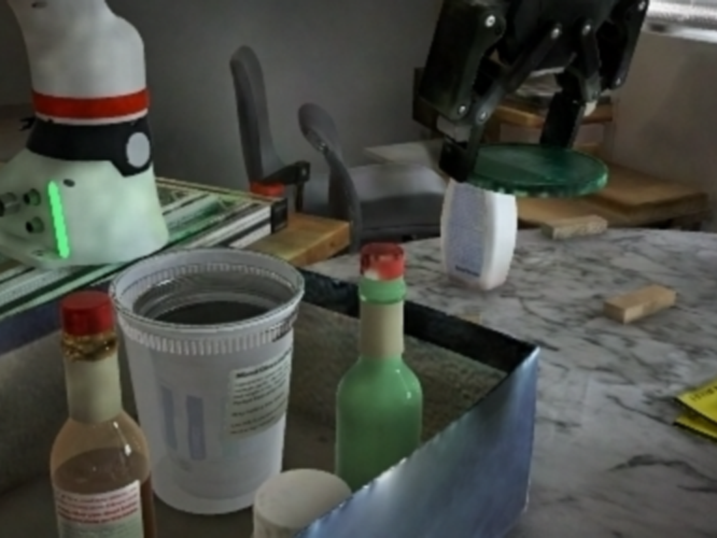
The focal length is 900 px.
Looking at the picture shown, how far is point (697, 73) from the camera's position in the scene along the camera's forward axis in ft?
7.565

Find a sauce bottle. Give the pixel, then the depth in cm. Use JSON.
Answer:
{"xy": [112, 492], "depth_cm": 43.5}

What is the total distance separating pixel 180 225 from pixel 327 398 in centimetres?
49.9

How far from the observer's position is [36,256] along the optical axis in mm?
904

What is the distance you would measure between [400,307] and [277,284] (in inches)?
4.51

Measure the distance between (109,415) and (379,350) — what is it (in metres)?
0.145

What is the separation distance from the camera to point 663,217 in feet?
7.227

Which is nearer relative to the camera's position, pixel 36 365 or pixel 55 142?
pixel 36 365

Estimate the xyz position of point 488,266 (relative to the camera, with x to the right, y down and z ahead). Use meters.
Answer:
(0.127, -0.003, 0.876)

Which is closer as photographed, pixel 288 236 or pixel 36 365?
pixel 36 365

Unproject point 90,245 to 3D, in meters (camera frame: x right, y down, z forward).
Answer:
(-0.271, -0.024, 0.909)

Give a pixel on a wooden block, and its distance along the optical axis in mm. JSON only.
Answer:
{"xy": [585, 225], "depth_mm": 1047}

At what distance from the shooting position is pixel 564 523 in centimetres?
55.6

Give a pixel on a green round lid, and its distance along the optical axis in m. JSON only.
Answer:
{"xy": [512, 159], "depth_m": 0.529}

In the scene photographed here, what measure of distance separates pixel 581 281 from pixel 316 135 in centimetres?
62.4

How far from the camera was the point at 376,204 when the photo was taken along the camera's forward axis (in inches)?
85.02

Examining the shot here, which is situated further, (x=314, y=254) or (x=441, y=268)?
(x=314, y=254)

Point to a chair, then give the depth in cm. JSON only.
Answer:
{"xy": [344, 187], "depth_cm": 136.8}

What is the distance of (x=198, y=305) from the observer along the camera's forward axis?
0.585 metres

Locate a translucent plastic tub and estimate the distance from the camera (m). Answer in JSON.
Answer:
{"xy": [185, 387], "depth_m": 0.510}

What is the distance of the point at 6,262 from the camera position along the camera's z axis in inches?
40.32

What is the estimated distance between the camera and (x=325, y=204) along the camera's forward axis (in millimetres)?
2181
